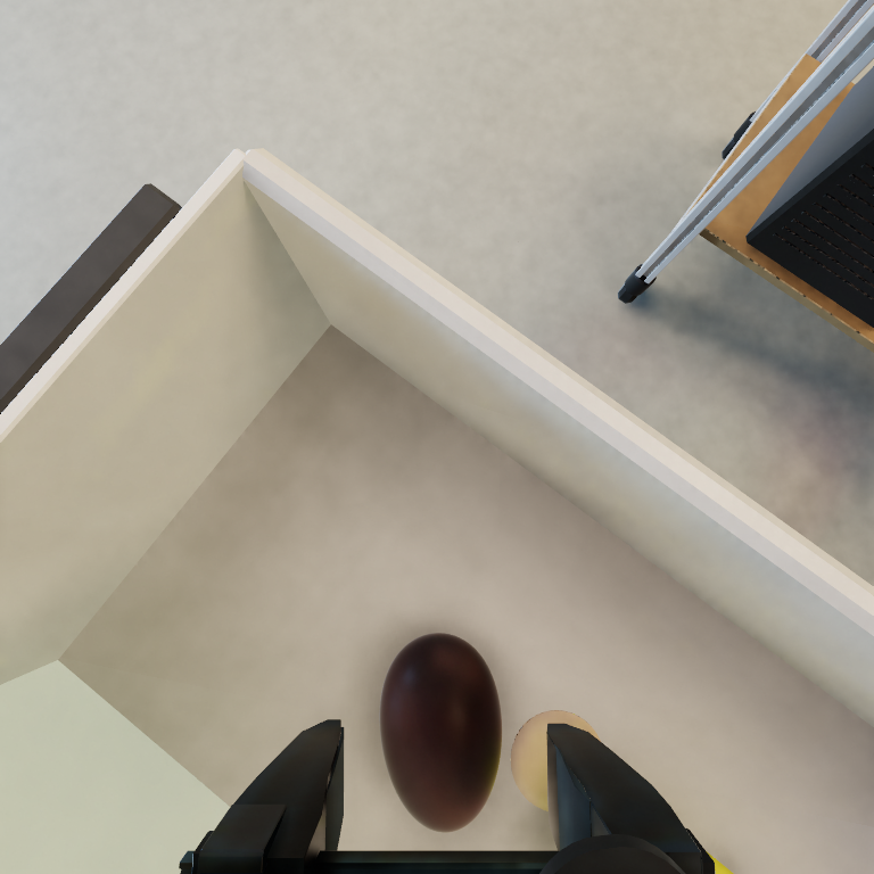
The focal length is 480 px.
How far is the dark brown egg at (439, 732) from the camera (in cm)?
14.7
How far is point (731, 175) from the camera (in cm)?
40.2
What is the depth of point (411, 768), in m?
0.14
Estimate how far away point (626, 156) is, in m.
0.69
